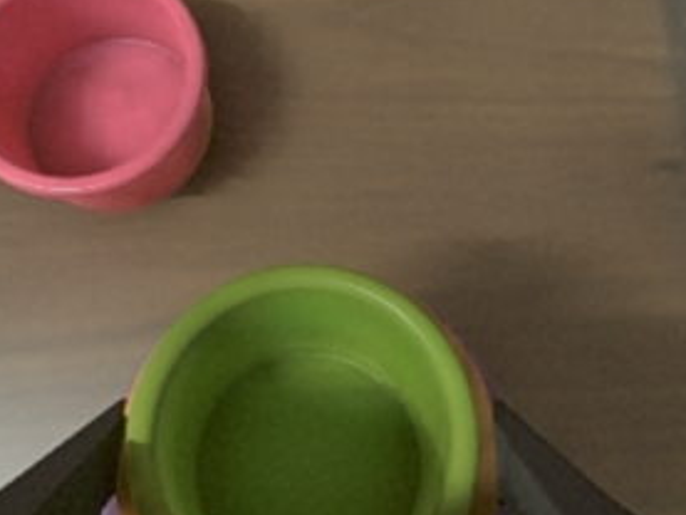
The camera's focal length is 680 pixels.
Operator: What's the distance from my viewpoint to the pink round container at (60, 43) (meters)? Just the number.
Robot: 0.207
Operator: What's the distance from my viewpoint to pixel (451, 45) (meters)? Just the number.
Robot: 0.220
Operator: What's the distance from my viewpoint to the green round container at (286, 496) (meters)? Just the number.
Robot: 0.126
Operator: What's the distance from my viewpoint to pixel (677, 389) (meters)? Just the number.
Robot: 0.205
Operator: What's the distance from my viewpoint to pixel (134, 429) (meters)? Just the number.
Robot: 0.097
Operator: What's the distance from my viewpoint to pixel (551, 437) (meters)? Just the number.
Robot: 0.202
